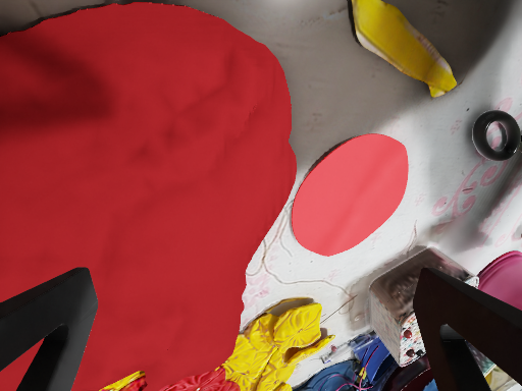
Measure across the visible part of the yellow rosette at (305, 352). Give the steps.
Real size ≈ 5.2 cm
Edges: (287, 363), (335, 337)
Size in the image = √((335 - 287)² + (363 - 337)²) = 55 px
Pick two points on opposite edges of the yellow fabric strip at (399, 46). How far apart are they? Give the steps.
Real size ≈ 2.3 cm
Edges: (386, 60), (416, 30)
Size in the image = √((416 - 386)² + (60 - 30)²) = 42 px
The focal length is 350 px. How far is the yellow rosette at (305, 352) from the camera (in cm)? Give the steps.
Distance = focal length · real size / size in the image = 350 · 5.2 / 55 = 33.1 cm
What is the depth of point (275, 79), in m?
0.174
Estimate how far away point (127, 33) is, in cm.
13.5
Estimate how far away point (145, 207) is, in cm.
17.0
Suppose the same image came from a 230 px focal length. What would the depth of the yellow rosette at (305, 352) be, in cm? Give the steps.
Distance = focal length · real size / size in the image = 230 · 5.2 / 55 = 21.7 cm
